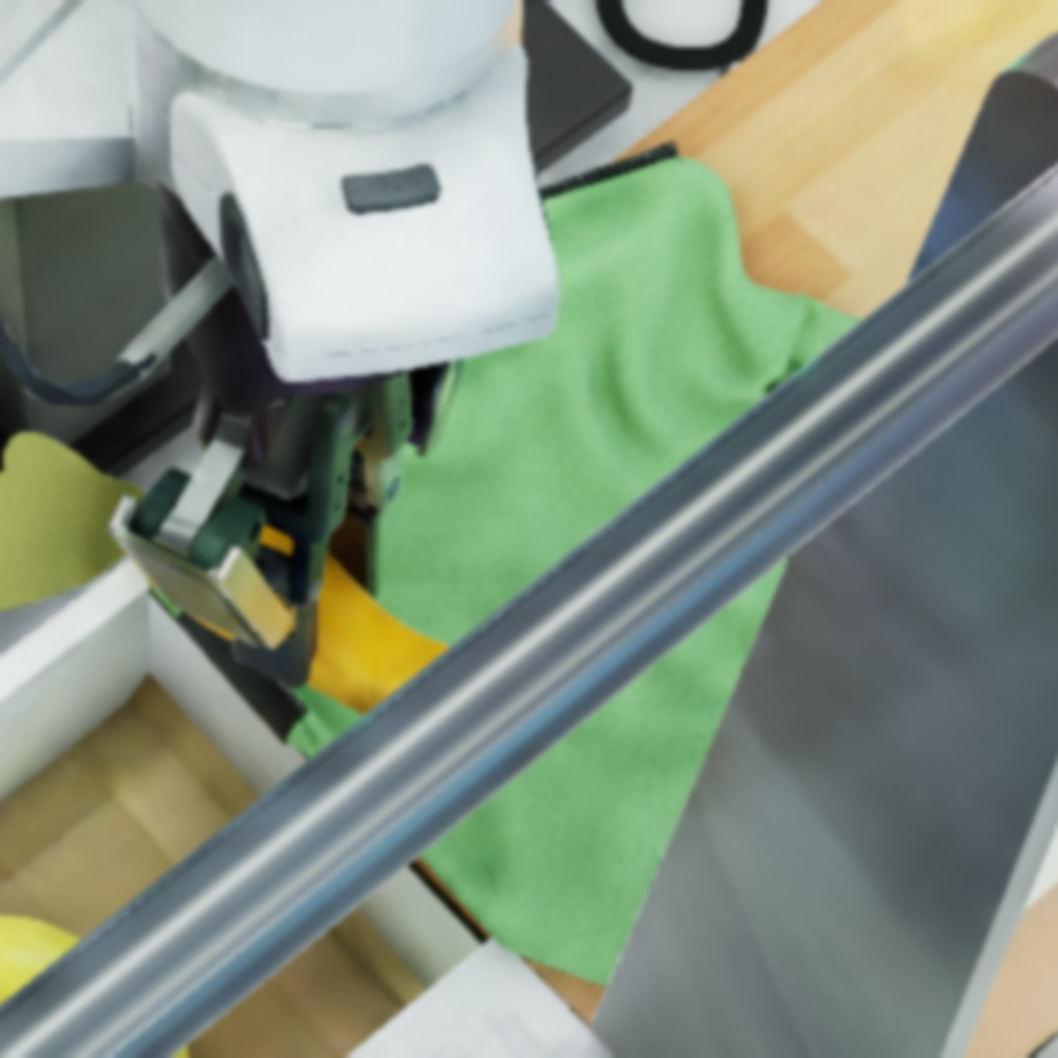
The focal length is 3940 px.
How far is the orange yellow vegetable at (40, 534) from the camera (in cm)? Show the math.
Real span ≈ 4.4 cm
Opposite edges: (5, 449), (64, 591)
Span in the image = √((64 − 5)² + (591 − 449)²) = 154 px
Distance from the camera = focal length × real span / span in the image = 3940 × 4.4 / 154 = 112.6 cm
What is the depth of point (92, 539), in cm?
105.7
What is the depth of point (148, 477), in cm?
180.3
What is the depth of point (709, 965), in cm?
96.5
